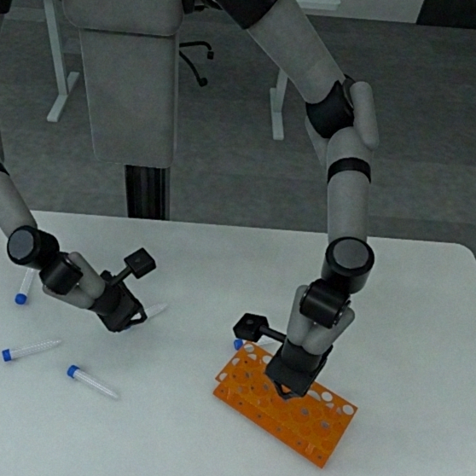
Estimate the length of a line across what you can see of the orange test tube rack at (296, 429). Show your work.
Actual size ≈ 21.5 cm
Opposite edges: (226, 365), (340, 438)
Apparent size = √((340 - 226)² + (438 - 365)²) = 135 px
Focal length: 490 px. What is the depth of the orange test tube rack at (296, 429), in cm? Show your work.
Distance from the camera = focal length · actual size / apparent size = 490 · 21.5 / 135 = 78.0 cm
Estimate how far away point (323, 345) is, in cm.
67.0
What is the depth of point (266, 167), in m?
2.624
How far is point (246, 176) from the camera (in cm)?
256.4
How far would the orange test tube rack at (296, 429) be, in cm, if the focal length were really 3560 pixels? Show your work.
Distance from the camera = focal length · actual size / apparent size = 3560 · 21.5 / 135 = 567.0 cm
